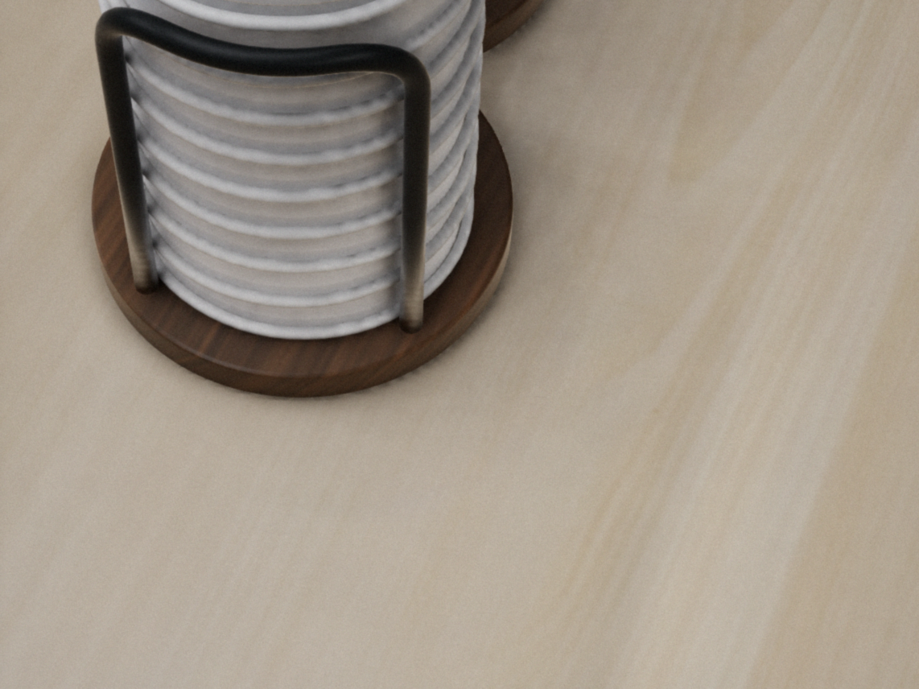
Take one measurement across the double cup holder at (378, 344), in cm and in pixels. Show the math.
Actual size ≈ 11.0 cm
Edges: (92, 186), (509, 246)
Size in pixels = √((509 − 92)² + (246 − 186)²) = 421 px
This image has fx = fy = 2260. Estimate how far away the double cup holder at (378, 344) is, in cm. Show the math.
Depth = focal length × actual size ÷ size in pixels = 2260 × 11.0 ÷ 421 = 59.0 cm
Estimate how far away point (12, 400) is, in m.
0.568
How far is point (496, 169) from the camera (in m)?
0.599
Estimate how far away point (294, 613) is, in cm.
54.2
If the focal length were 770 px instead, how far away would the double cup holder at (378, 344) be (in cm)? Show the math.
Depth = focal length × actual size ÷ size in pixels = 770 × 11.0 ÷ 421 = 20.1 cm
